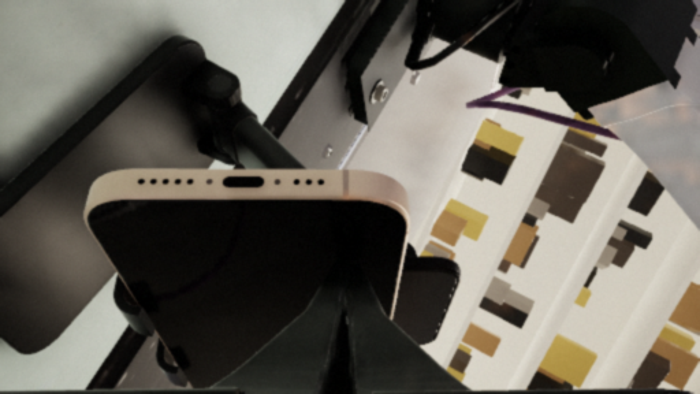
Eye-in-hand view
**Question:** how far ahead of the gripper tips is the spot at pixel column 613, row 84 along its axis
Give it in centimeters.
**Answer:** The spot at pixel column 613, row 84 is 19.8 centimeters ahead.

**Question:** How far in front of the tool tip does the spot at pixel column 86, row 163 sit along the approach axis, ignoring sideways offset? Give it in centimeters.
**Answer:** 5.5 centimeters along the approach axis.

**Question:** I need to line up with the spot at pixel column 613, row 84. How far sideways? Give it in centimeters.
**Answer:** 15.2 centimeters right, more or less.

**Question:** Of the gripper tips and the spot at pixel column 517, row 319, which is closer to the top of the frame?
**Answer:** The gripper tips are nearer the top of the frame than the spot at pixel column 517, row 319.

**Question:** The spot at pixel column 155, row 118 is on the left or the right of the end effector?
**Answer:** Looks like left.

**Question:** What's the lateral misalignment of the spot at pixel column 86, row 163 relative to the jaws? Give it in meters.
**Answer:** I'd say 0.083 meters left.

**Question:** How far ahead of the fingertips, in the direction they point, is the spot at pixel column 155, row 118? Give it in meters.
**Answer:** It's 0.082 meters.

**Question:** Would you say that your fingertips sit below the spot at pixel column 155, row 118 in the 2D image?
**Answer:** Yes.

